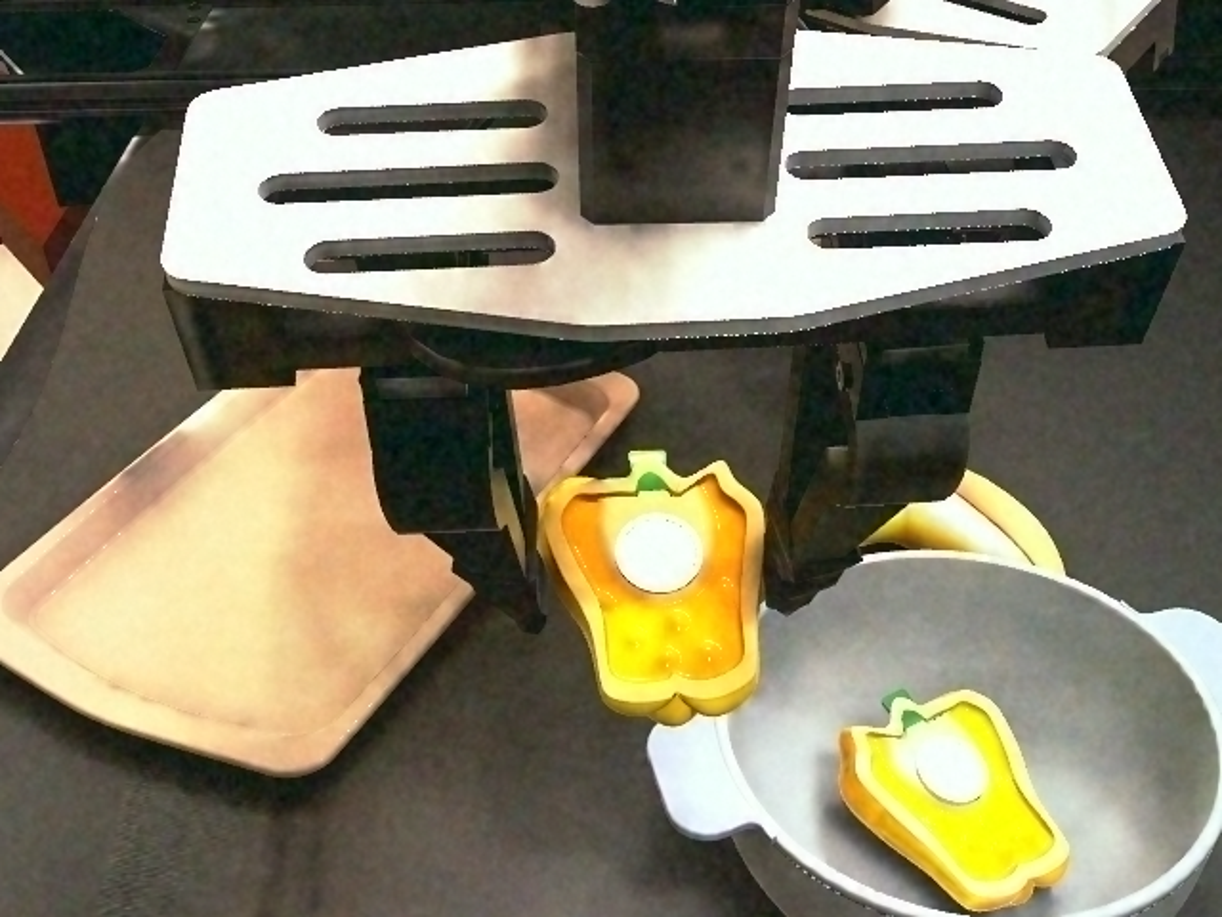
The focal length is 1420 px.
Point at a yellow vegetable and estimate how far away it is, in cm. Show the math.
Pixel: (642, 606)
Edges: (578, 625), (763, 546)
Span in pixels = √((763 − 578)² + (625 − 546)²) = 201 px
True span ≈ 4.2 cm
Depth = focal length × true span ÷ span in pixels = 1420 × 4.2 ÷ 201 = 29.7 cm
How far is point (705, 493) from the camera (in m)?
0.307
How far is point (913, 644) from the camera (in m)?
0.409
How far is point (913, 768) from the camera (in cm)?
36.6
